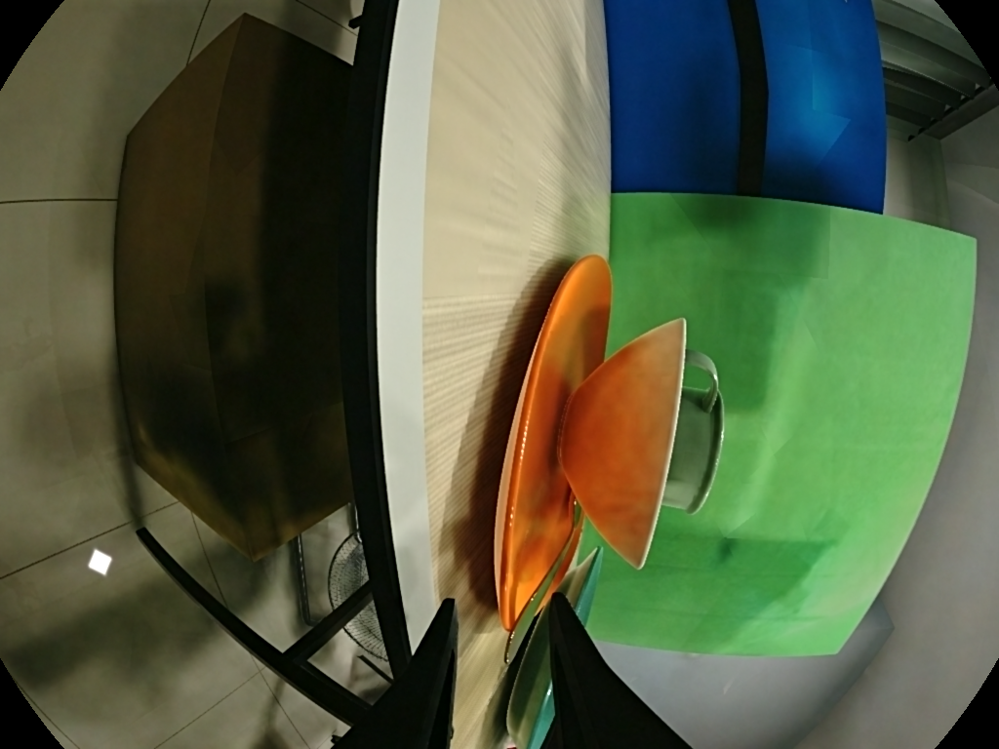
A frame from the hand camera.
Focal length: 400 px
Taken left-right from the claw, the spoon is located 0.6 inches right.
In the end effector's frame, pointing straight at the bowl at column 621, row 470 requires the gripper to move down.
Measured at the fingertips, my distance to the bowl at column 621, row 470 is 4.2 inches.
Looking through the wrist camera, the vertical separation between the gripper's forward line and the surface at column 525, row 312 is 2.4 inches up.
